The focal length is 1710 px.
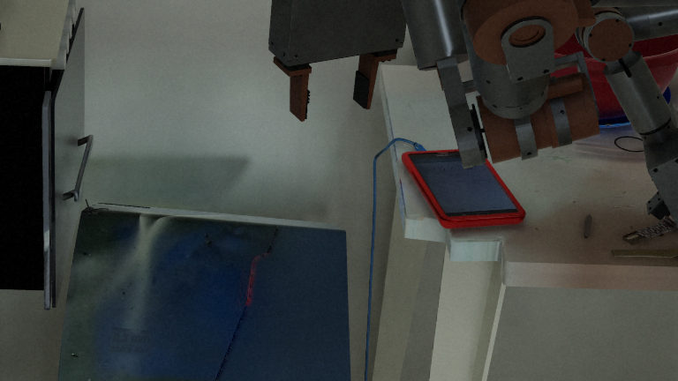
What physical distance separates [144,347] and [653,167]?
29.62 inches

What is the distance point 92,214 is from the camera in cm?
240.9

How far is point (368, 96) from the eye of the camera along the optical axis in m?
1.867

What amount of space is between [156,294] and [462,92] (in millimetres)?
800

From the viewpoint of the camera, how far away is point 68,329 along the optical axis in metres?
2.293

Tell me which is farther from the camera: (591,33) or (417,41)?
(591,33)

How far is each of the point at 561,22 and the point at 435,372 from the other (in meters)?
0.966

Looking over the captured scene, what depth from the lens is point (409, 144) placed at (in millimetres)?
2281

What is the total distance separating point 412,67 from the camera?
2.508 m

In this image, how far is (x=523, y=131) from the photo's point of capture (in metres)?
1.659

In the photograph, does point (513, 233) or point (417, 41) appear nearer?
point (417, 41)

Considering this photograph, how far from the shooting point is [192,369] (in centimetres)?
229.0

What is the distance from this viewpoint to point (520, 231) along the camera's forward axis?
2088 millimetres

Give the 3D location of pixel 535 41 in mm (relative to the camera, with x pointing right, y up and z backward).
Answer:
(152, 115, -1321)

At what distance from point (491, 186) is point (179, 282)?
484 mm

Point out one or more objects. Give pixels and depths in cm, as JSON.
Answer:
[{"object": "silver watch", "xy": [629, 237], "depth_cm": 209.1}, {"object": "tablet", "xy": [454, 191], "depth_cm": 213.4}, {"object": "blue charging cable", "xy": [418, 145], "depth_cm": 224.4}]

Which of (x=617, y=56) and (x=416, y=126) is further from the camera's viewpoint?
(x=416, y=126)

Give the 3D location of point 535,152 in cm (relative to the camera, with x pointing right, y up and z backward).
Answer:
(19.3, 3.8, -167.6)
